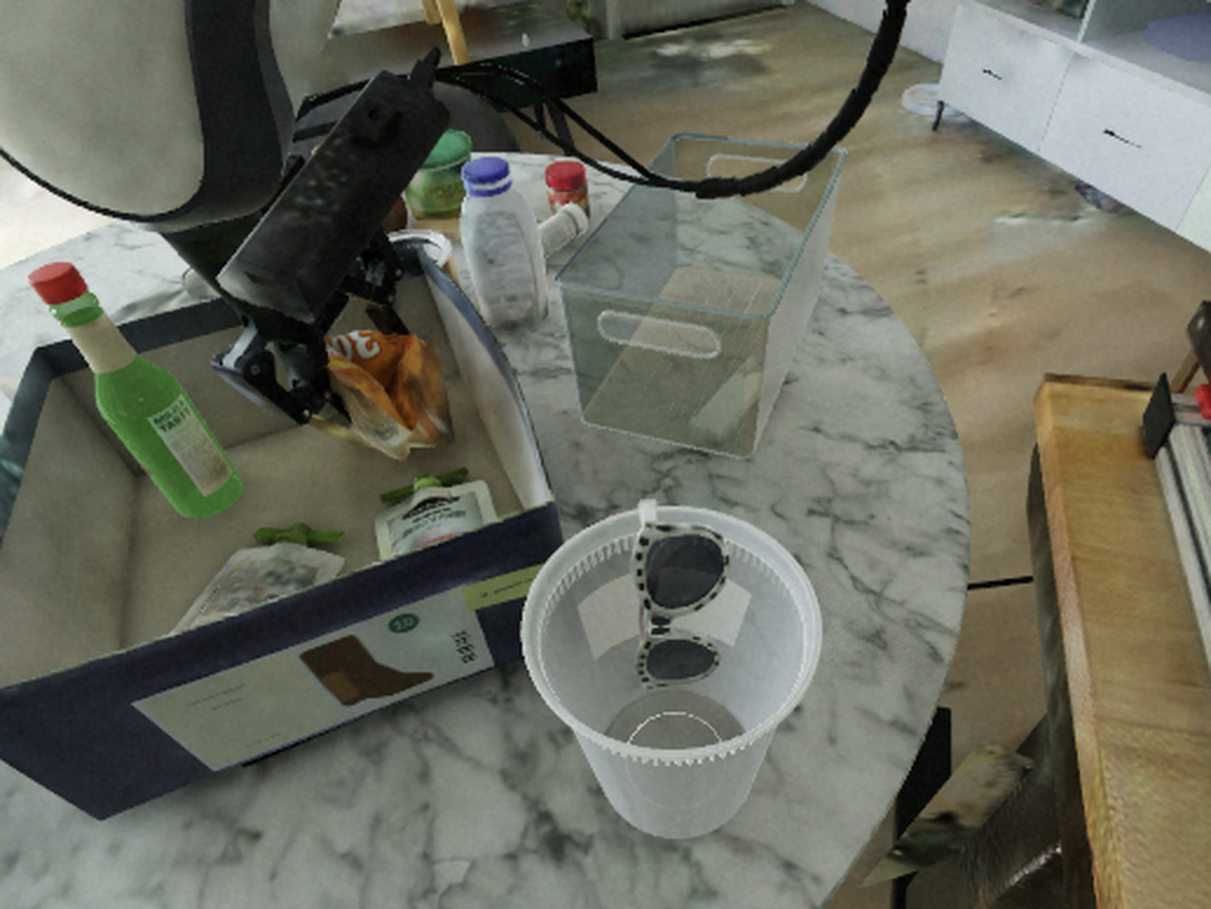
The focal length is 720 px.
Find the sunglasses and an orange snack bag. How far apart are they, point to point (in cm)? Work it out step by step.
Sunglasses: at (694, 577), depth ~ 32.4 cm
Orange snack bag: at (390, 366), depth ~ 50.5 cm
Gap in the image plane ~ 24.1 cm
Depth gap = 50.5 - 32.4 = 18.1 cm
Total distance = sqrt(gap in the image plane**2 + depth gap**2) = sqrt(24.1**2 + 18.1**2) = 30.1 cm
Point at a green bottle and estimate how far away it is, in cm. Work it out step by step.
Pixel: (169, 443)
Opposite edges: (65, 302), (225, 508)
Size in the image = sqrt((225 - 65)**2 + (508 - 302)**2) = 261 px
Physical size ~ 16.0 cm
Depth = focal length * physical size / size in the image = 720 * 16.0 / 261 = 44.1 cm
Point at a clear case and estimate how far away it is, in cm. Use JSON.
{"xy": [699, 326], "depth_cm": 46.0}
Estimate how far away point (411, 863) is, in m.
0.365
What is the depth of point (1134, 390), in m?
0.597
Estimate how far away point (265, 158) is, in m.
0.231
